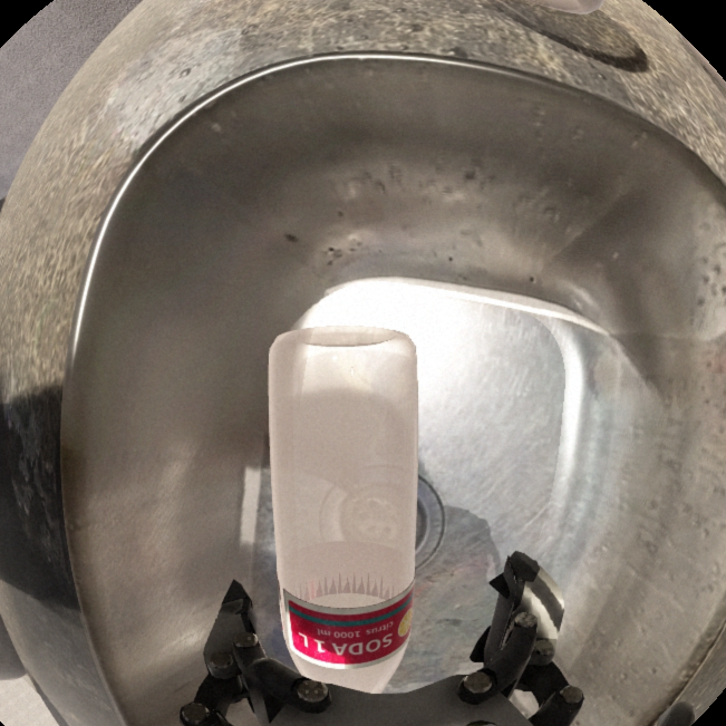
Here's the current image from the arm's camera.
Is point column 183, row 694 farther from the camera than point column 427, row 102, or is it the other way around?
point column 183, row 694
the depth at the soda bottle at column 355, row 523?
13.7 centimetres
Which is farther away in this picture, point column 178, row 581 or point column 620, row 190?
point column 178, row 581
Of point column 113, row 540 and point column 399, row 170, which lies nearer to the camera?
point column 113, row 540
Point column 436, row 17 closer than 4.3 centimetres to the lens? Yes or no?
no
